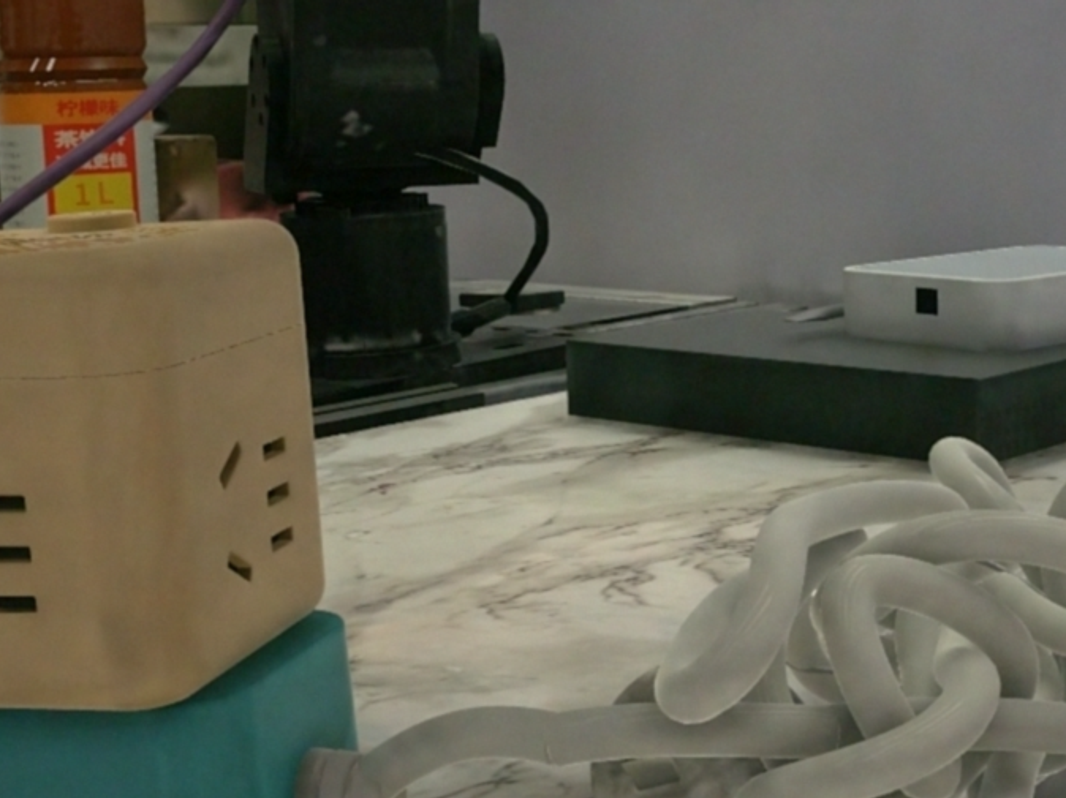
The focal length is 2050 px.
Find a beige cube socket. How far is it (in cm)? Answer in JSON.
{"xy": [109, 463], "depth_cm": 24.7}
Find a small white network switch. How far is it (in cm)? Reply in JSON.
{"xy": [975, 319], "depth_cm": 62.1}
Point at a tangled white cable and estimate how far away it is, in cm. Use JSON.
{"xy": [963, 533], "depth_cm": 27.1}
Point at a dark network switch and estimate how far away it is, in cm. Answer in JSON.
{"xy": [816, 362], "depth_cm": 60.8}
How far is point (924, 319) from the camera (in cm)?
63.7
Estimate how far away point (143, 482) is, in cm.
24.9
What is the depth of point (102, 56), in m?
1.08
